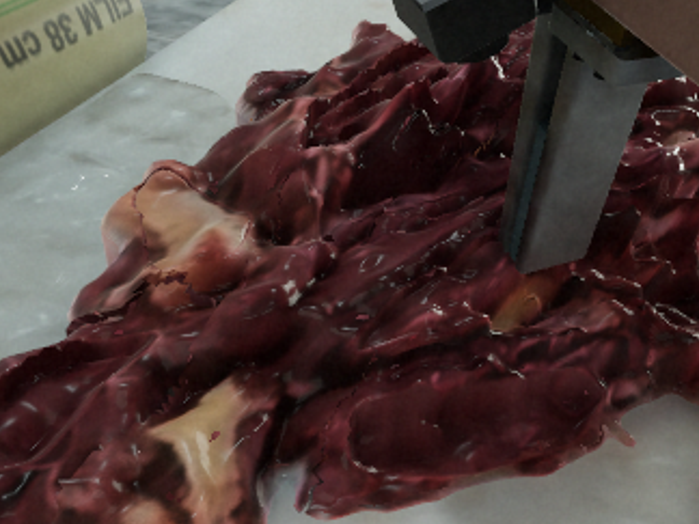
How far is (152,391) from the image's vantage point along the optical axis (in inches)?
10.56

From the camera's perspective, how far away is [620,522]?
0.815 feet

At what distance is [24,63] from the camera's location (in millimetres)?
410

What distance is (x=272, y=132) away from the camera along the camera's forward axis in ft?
0.98

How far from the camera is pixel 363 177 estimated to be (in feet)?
0.95

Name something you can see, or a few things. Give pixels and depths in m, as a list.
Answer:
- beef strip [490, 298]: 0.273 m

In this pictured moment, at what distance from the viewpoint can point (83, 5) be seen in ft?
1.45

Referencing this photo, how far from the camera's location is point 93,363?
285mm

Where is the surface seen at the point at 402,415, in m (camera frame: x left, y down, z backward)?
(-0.015, 0.041, -0.260)

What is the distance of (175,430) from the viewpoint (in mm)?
249

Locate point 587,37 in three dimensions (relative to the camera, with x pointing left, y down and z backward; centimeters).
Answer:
(-5.0, -4.7, -20.0)

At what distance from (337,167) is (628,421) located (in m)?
0.11
